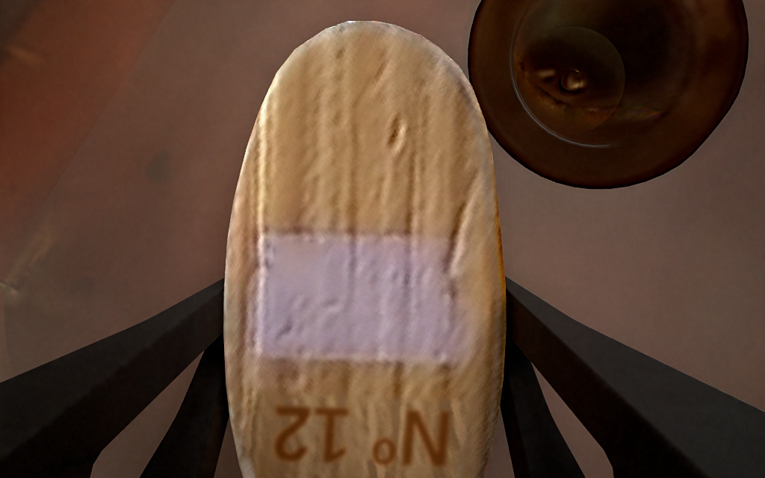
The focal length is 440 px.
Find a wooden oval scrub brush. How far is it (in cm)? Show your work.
Pixel: (353, 156)
Opposite edges: (226, 249), (502, 249)
Size in pixels = 502 - 226 = 276 px
Actual size: about 6.0 cm
Distance = focal length * actual size / size in pixels = 440 * 6.0 / 276 = 9.6 cm
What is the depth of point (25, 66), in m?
0.131
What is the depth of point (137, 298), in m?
0.145
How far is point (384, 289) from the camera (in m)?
0.093
